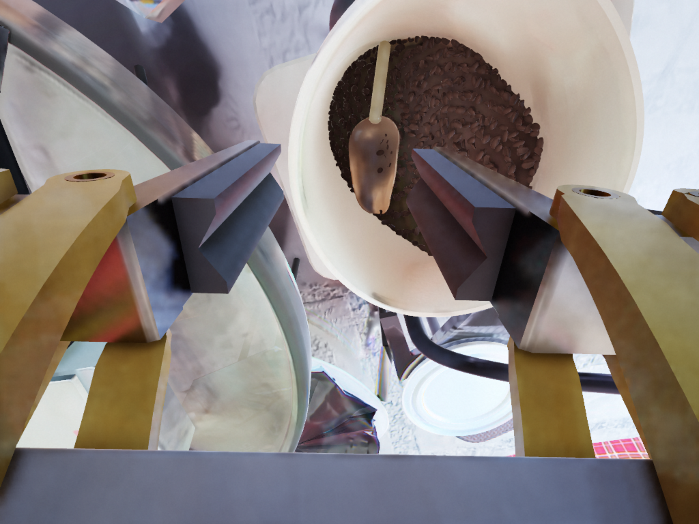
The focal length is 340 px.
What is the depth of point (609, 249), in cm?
3.2
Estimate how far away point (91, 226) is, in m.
0.034
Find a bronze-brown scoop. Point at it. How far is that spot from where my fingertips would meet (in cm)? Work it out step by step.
Where the fingertips would meet: at (345, 172), depth ~ 12.7 cm
Bronze-brown scoop: at (362, 169), depth ~ 41.5 cm
Ahead = object depth - fingertip depth = 41.5 - 12.7 = 28.8 cm
Right of the fingertips ~ 1.8 cm
Down from the fingertips ~ -8.0 cm
Distance = sqrt(ahead**2 + right**2 + down**2) = sqrt(28.8**2 + 1.8**2 + (-8.0)**2) = 29.9 cm
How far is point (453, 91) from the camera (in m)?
0.360
